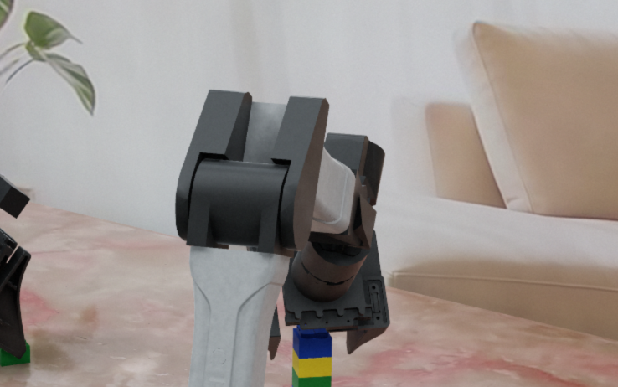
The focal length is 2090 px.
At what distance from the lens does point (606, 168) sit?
223.1cm

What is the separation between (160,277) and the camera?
248.3 centimetres

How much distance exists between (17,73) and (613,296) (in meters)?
0.91

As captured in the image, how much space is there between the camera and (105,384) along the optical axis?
2.16 m

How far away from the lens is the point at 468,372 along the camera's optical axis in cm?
220.6

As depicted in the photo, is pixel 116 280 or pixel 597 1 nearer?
pixel 597 1

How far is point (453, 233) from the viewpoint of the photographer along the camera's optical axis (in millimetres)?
2395

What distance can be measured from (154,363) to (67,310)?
194mm

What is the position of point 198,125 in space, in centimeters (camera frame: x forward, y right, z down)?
(155.4, -8.2, -5.1)

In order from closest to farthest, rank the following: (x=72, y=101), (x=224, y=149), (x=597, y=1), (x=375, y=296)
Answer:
(x=224, y=149), (x=375, y=296), (x=597, y=1), (x=72, y=101)

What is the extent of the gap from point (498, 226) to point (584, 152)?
0.16 m

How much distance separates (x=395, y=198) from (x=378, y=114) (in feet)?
0.34

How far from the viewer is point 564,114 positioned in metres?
2.24

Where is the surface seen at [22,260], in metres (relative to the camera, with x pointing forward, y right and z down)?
(2.160, -0.297, 0.070)

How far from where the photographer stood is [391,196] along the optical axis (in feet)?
7.98

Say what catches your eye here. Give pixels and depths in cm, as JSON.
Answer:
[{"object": "yellow toy brick", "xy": [305, 364], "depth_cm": 197.1}, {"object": "green toy brick", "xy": [4, 358], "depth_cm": 219.6}]

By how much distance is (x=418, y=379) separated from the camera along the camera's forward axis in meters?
2.19

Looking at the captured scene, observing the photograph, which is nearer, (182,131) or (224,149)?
(224,149)
